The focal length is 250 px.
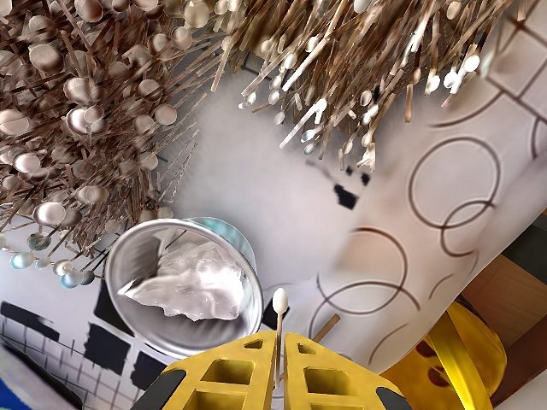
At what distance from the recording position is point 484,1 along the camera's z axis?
0.331 ft

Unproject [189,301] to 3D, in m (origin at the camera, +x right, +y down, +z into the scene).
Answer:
(-0.046, 0.052, 0.137)

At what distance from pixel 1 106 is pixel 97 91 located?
0.050 m

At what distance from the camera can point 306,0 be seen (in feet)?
0.328

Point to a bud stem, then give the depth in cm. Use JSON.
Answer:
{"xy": [278, 307], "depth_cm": 7.7}

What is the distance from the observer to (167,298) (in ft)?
0.434

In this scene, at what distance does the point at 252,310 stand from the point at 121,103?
0.397ft

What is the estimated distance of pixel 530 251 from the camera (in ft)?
0.759

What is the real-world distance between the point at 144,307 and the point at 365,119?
15.5 cm

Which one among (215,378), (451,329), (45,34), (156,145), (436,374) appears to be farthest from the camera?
(436,374)

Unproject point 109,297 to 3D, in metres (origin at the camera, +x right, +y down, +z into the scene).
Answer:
(-0.087, 0.050, 0.134)

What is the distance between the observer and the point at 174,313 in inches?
5.47

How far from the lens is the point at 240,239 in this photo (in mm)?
139

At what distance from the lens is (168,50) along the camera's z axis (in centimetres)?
11.0

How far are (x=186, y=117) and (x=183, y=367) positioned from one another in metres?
0.116

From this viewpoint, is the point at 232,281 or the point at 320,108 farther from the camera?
the point at 232,281

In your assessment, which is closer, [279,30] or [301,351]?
[301,351]

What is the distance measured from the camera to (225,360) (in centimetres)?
6.7
